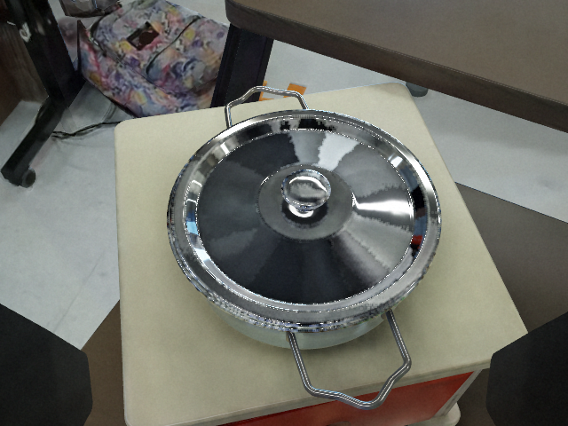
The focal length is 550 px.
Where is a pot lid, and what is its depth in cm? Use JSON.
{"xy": [265, 216], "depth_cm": 19.5}
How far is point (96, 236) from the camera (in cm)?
123.1
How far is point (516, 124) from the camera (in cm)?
142.9
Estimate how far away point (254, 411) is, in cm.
18.9
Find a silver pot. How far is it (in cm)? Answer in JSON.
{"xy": [343, 331], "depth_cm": 18.6}
